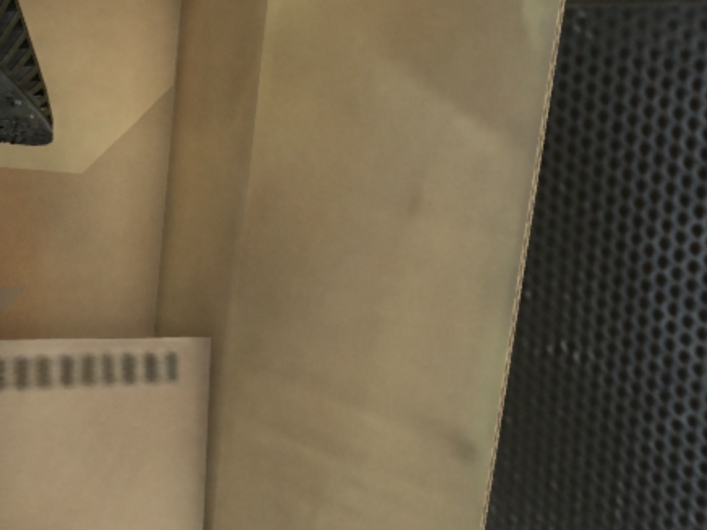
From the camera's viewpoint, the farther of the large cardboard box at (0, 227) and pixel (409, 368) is the large cardboard box at (0, 227).
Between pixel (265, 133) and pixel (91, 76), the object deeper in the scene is pixel (91, 76).
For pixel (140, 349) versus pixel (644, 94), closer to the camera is pixel (140, 349).
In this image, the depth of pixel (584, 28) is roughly 37.0 cm.
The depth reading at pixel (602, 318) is 38.6 cm.
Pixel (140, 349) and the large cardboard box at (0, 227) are 7.7 cm apart.
